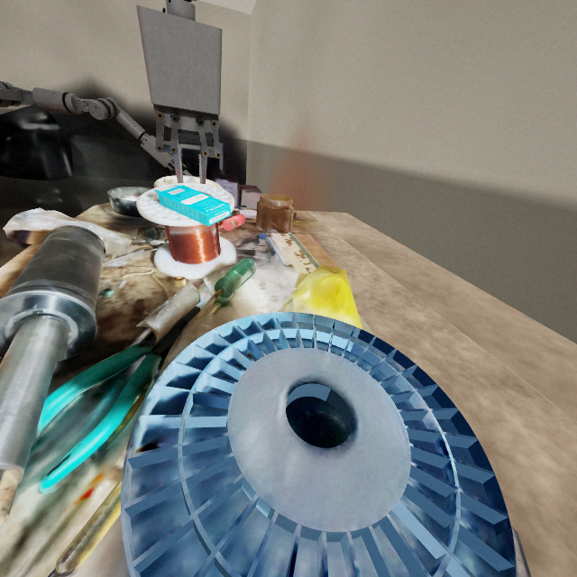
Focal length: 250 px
Along the viewing direction, how far away is the blue carton at (188, 198)? I need it in centimeters.
Answer: 31.9
Now determine: the spot at (188, 81) or the spot at (295, 325), which is farther from the camera?
Answer: spot at (188, 81)
From this vantage point, how far off is the teal handled pliers at (85, 381)? I need it in centimeters.
Answer: 18.1
camera to the spot at (351, 311) distance pls
I need it in centimeters.
Answer: 23.1
how much further is the spot at (293, 283) than the spot at (150, 502) from the cam
I need it in centimeters.
Answer: 28.5
